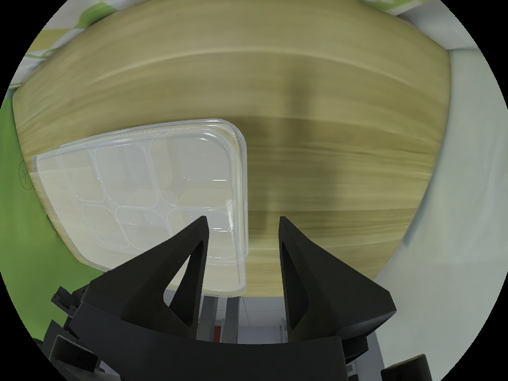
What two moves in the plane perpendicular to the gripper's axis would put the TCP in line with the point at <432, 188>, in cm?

Go 34.9 centimetres right and 4.4 centimetres down.

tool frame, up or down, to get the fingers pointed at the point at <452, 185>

The gripper should go down.

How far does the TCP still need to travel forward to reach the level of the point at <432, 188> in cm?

About 11.9 centimetres, forward only.

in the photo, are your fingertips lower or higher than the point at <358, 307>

In the photo, the fingertips appear higher than the point at <358, 307>.

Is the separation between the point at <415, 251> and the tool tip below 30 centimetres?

No

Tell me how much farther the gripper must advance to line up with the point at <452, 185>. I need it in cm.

Around 8.1 centimetres forward.

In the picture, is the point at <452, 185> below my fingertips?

No.

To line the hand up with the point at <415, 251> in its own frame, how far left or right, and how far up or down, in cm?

Go 36.2 centimetres right and 18.6 centimetres down.

